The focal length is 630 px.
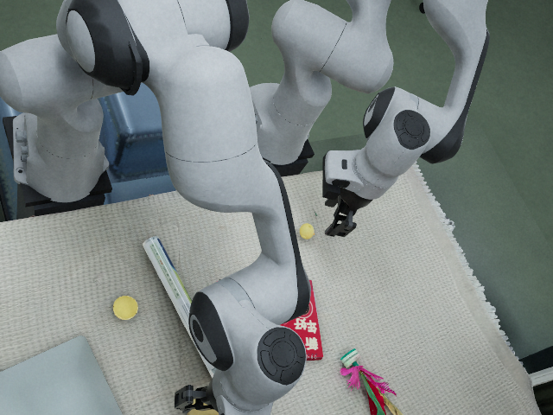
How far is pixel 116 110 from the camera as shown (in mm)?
1379

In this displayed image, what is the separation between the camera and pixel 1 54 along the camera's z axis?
0.927 meters

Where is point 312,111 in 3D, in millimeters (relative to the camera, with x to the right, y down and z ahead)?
(76, -205, 1336)

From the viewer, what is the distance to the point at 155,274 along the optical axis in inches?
49.48

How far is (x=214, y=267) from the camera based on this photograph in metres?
1.309

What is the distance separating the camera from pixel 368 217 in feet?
4.978

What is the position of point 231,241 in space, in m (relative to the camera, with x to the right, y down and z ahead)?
(-0.098, 0.073, 1.352)

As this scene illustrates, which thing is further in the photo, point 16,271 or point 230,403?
point 16,271

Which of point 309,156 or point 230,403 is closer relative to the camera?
point 230,403

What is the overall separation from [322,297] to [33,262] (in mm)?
596

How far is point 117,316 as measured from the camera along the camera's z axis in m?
1.169

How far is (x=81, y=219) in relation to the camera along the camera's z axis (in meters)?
1.256

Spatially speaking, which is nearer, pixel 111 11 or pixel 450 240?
pixel 111 11

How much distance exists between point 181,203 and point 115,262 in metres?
0.197

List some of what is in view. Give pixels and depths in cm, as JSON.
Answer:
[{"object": "colourful shuttlecock", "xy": [351, 355], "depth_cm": 128.4}]

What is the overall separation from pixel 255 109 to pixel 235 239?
0.311 meters

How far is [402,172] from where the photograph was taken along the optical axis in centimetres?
110.1

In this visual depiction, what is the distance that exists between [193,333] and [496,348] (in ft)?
2.919
